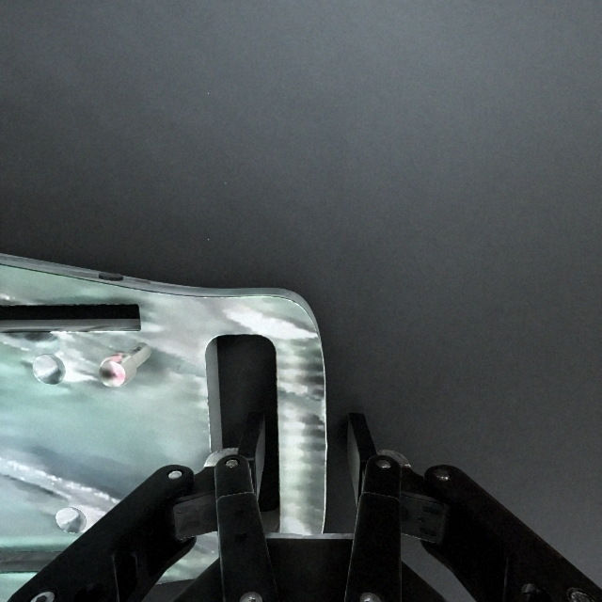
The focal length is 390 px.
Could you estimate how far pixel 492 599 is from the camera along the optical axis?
0.11 meters

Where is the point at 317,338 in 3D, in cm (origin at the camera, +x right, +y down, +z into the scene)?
(0.7, 1.5, 15.4)

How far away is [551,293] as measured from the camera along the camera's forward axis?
0.562ft

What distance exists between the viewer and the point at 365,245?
16.8cm

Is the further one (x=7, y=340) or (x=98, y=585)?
(x=7, y=340)

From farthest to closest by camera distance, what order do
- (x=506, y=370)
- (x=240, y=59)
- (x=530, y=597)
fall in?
(x=506, y=370) > (x=240, y=59) > (x=530, y=597)

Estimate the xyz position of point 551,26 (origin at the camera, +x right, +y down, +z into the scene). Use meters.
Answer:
(0.097, -0.106, 0.151)

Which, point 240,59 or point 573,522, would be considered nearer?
point 240,59

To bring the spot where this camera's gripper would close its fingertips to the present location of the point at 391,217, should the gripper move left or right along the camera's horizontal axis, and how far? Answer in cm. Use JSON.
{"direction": "right", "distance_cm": 3.6}

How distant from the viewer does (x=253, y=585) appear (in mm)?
87

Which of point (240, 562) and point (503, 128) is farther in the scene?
point (503, 128)

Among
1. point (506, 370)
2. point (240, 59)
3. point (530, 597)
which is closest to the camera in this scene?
point (530, 597)

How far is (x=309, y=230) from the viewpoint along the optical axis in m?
0.17

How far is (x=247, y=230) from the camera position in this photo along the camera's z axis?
16.7 centimetres

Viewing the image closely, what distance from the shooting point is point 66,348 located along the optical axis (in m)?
0.15

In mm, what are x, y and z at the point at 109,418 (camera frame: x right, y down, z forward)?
(-79, 48, 161)

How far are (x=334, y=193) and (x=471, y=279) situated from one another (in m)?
0.07

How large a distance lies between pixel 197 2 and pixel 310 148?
0.227 feet

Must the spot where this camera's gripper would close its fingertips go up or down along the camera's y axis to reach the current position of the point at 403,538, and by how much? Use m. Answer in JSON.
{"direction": "down", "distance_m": 0.058}

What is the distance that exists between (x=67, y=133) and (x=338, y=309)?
135 millimetres

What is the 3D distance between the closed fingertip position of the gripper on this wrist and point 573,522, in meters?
0.14

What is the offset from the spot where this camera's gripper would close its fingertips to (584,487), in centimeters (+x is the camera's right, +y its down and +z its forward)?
(13.5, 3.0, 0.4)

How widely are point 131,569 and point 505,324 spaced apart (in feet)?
0.55

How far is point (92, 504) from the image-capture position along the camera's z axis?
0.17m

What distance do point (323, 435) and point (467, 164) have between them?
0.417ft

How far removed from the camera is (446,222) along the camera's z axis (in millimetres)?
166

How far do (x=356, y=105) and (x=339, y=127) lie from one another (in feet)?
0.04
